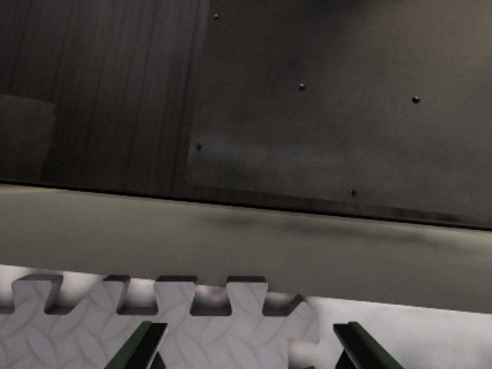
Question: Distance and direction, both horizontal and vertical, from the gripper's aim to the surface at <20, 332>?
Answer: Left by 143 millimetres, down by 18 millimetres

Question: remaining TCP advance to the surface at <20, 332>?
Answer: 21 millimetres

